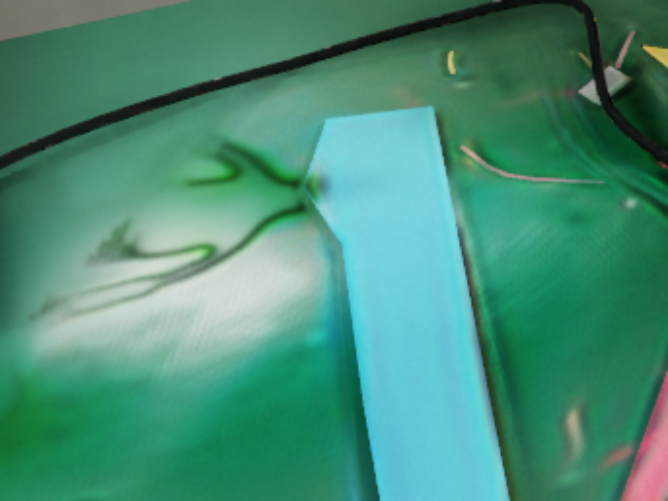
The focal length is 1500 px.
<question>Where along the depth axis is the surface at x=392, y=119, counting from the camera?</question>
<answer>About 0.491 metres.</answer>
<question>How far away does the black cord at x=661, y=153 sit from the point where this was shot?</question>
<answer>Approximately 0.462 metres.</answer>
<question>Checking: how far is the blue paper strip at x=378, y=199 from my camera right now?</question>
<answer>It's about 0.471 metres away.</answer>
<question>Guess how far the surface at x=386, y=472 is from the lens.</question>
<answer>Somewhere near 0.412 metres.</answer>
